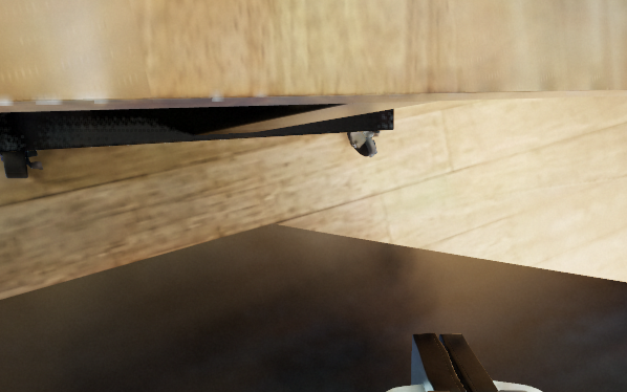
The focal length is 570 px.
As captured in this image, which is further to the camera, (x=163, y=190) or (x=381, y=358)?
(x=163, y=190)

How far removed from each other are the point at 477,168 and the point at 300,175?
432 mm

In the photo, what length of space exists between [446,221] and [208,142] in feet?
1.767

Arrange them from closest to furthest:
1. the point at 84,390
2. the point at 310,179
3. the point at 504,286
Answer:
the point at 84,390
the point at 504,286
the point at 310,179

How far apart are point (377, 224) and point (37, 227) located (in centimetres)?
60.1

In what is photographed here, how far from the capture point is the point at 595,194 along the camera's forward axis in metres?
1.417

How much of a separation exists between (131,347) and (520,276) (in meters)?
0.305

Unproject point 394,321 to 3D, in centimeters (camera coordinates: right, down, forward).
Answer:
(5.6, 8.6, 38.3)

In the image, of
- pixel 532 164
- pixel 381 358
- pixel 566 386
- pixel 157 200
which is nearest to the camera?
pixel 566 386

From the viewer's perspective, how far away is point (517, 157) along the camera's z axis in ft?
4.229

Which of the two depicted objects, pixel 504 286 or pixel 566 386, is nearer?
pixel 566 386

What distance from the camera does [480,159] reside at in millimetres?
1238

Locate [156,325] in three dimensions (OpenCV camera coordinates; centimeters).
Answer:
(-13.5, 11.2, 48.9)

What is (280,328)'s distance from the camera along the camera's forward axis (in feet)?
1.364

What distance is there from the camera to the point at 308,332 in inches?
15.55

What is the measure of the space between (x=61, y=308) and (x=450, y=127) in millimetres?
849

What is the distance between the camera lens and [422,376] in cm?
14.6

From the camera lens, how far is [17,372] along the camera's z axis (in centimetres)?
44.1

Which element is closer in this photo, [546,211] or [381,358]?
[381,358]

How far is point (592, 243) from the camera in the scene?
141.9 cm

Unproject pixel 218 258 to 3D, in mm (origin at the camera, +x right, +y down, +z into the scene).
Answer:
(-120, 80, 722)

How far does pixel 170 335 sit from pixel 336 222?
0.647 metres

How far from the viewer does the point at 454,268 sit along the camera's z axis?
18.66 inches
